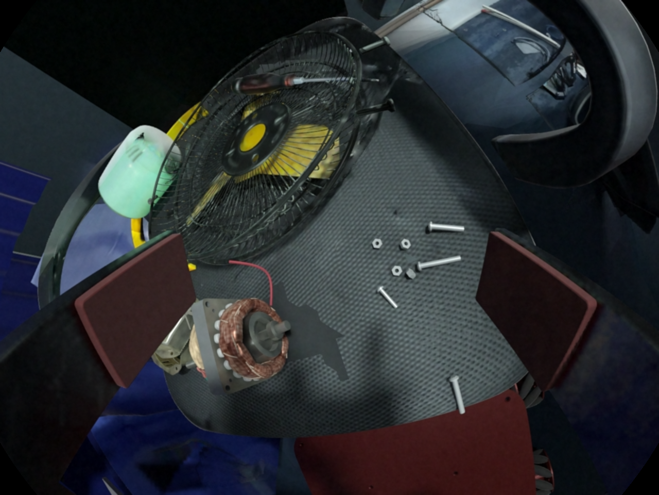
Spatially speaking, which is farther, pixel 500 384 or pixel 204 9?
pixel 204 9

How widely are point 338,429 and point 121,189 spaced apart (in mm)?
417

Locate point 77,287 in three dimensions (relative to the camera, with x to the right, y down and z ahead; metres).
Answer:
(-0.052, 0.008, 0.036)

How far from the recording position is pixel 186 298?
0.239 feet

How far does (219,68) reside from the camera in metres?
0.361

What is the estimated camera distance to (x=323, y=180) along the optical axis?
25.6cm

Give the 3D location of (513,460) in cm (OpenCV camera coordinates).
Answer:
(37.8, 43.6, 32.0)

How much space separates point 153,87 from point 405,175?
1.524ft

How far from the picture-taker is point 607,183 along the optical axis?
0.524 metres

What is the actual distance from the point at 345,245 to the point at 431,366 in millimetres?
127

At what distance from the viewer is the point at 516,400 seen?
356mm

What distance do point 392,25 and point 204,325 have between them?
149.0 centimetres

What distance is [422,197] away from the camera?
8.35 inches

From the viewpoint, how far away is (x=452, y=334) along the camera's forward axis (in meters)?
0.182

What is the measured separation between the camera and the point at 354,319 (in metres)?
0.218

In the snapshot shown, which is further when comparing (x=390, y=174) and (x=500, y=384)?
(x=390, y=174)

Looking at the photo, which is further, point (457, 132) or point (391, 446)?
point (391, 446)
